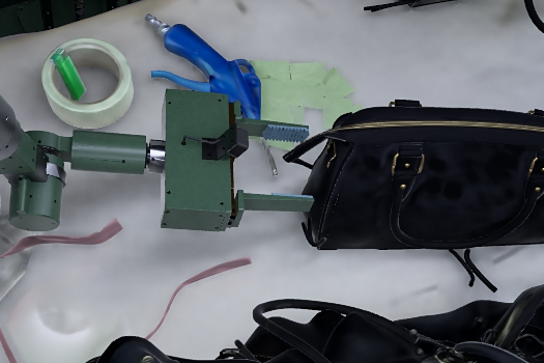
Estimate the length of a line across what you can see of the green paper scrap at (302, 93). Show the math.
Actual size ≈ 4.4 cm
Opposite edges: (290, 92), (324, 96)
Size in the image = √((324 - 290)² + (96 - 92)²) = 34 px
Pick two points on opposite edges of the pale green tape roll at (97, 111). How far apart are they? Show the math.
Actual size ≈ 11.1 cm
Opposite edges: (74, 39), (103, 126)
Size in the image = √((103 - 74)² + (126 - 39)²) = 92 px
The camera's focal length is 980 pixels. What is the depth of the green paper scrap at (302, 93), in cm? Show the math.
Distance = focal length × actual size / size in the image = 980 × 4.4 / 34 = 126.8 cm
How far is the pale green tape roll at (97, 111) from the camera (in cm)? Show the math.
Distance = focal length × actual size / size in the image = 980 × 11.1 / 92 = 118.2 cm
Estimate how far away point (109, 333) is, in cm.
111.6
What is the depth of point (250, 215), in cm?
119.2
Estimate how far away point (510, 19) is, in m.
1.346
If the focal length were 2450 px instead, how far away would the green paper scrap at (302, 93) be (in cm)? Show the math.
Distance = focal length × actual size / size in the image = 2450 × 4.4 / 34 = 317.1 cm
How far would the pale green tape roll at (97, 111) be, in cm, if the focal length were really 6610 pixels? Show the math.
Distance = focal length × actual size / size in the image = 6610 × 11.1 / 92 = 797.5 cm
